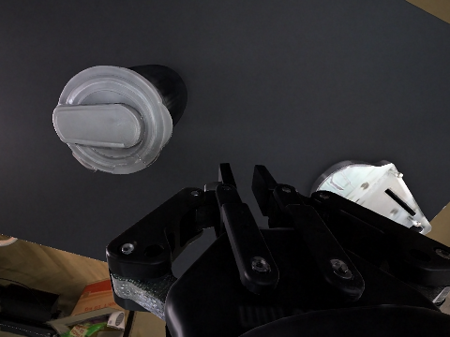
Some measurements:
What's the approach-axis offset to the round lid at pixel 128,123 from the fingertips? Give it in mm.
About 15 millimetres.

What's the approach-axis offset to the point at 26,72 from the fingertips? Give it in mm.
About 257 millimetres.

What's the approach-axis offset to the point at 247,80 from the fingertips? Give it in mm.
About 255 millimetres.

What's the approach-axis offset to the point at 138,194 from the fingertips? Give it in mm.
About 258 millimetres.

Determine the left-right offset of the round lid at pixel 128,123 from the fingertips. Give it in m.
Probably 0.085 metres to the left.

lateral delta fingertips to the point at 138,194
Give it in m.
0.160 metres to the left, approximately.

